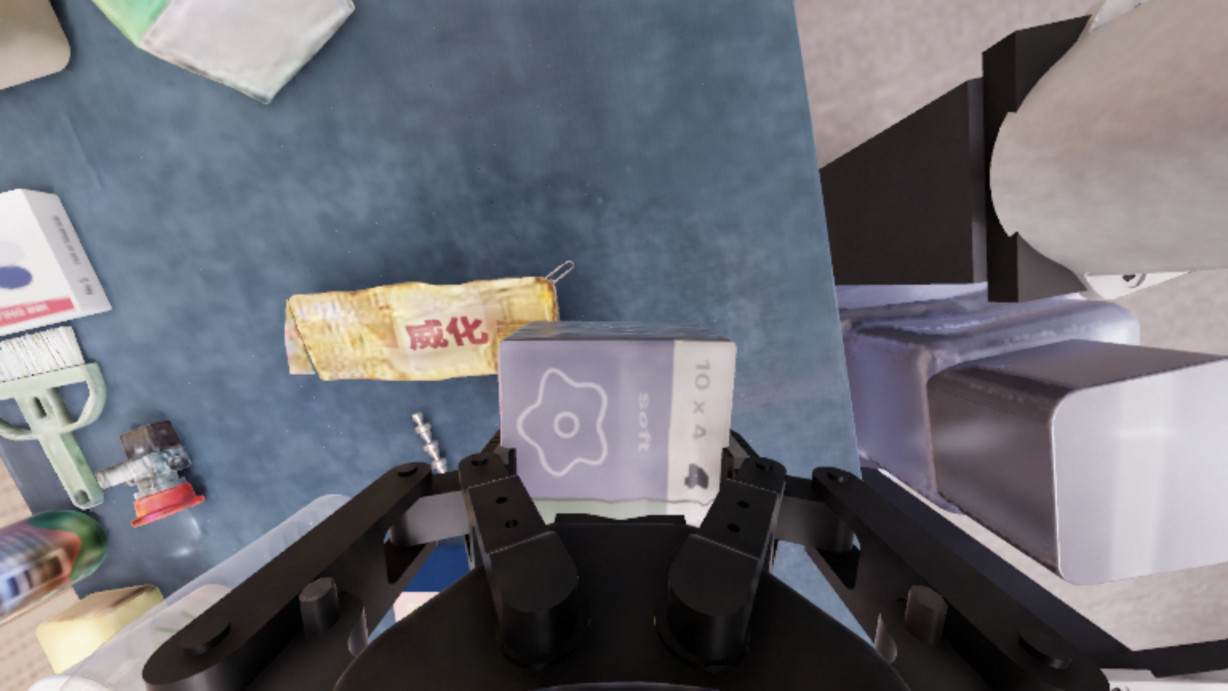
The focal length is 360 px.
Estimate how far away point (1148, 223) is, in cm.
19.2
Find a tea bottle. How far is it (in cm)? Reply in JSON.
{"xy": [26, 563], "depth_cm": 26.8}
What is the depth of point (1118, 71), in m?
0.19
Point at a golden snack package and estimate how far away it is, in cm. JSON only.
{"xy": [422, 319], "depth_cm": 22.4}
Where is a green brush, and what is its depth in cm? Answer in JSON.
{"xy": [18, 351], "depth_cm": 28.1}
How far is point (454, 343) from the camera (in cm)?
22.8
